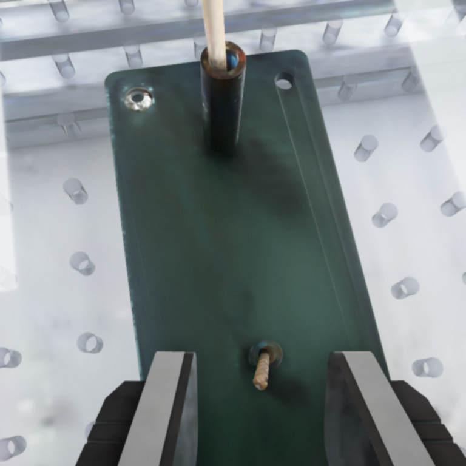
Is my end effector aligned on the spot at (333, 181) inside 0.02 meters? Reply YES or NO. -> NO.
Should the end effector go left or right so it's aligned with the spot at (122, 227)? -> Left.
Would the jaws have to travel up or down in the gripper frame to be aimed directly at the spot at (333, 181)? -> Up.
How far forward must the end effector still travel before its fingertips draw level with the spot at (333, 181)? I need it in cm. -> 8.5 centimeters.
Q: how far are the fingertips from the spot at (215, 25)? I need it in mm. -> 83 millimeters.
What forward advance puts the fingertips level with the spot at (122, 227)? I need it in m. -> 0.073 meters.
